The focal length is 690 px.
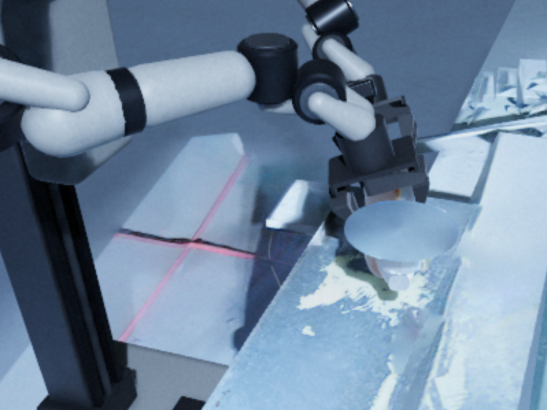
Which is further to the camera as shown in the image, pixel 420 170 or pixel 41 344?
pixel 41 344

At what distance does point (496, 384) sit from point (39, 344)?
90.1cm

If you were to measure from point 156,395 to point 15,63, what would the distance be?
41.01 inches

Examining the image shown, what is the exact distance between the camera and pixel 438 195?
42.04 inches

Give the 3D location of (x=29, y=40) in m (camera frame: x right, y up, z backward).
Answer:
(-0.311, 0.210, -0.905)

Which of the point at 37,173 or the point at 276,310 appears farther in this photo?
the point at 37,173

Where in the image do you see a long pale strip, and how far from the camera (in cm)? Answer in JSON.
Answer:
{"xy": [458, 359], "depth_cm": 74.1}

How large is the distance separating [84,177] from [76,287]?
311mm

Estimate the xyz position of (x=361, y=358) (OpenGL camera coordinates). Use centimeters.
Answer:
(9.7, -16.9, -75.4)

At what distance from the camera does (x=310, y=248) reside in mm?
939

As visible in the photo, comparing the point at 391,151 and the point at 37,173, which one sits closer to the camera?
the point at 391,151

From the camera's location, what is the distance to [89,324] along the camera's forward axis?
1.293 meters

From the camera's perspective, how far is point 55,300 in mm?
1220

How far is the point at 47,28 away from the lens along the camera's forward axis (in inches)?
35.65

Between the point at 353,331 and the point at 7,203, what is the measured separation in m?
0.638

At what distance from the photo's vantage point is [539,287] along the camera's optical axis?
836 mm

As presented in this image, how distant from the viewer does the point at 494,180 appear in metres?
1.065

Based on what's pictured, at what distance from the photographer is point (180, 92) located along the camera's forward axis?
2.186 ft
